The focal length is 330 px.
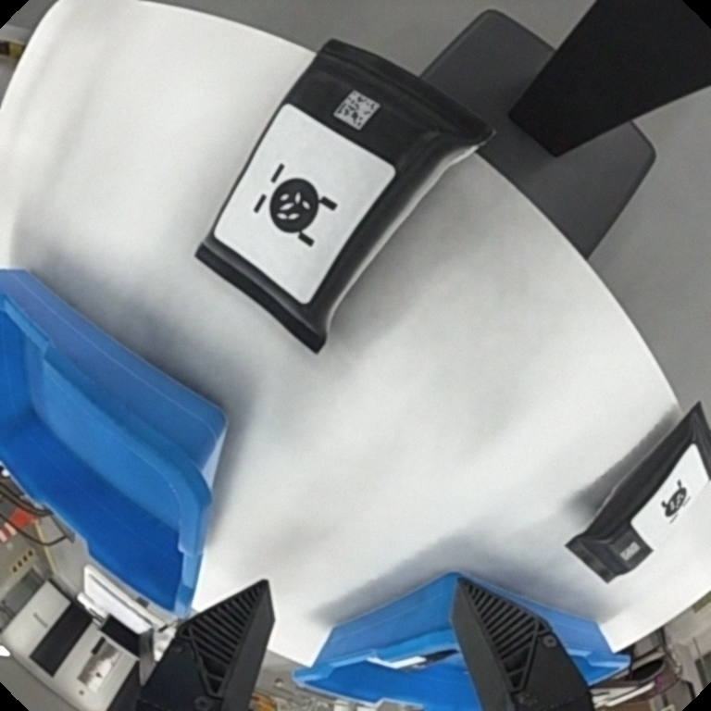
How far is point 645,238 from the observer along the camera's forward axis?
0.689 metres

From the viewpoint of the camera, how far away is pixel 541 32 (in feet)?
1.744

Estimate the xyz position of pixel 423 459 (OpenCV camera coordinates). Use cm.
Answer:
(4.0, 6.2, 18.8)

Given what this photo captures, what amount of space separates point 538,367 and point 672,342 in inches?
45.46

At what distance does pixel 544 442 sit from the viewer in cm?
17.1

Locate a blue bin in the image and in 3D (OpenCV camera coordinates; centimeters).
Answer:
(145,520), at (-21.3, 16.8, 26.3)

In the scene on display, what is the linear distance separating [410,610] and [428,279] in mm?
246

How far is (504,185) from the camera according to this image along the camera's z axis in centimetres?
13.1

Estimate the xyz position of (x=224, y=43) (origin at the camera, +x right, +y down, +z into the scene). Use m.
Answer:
(-0.075, -0.180, 0.120)

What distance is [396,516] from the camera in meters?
0.207

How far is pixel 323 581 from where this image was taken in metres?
0.253

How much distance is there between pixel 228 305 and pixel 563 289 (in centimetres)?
17.8

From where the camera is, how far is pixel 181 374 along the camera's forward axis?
0.198m

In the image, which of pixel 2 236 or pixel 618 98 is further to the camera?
pixel 618 98

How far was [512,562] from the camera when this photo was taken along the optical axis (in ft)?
0.689

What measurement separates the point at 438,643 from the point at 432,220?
0.777 feet

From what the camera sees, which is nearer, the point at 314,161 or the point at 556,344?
the point at 314,161

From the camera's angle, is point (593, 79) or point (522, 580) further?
point (593, 79)

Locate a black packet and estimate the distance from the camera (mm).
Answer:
(650, 521), 133 mm
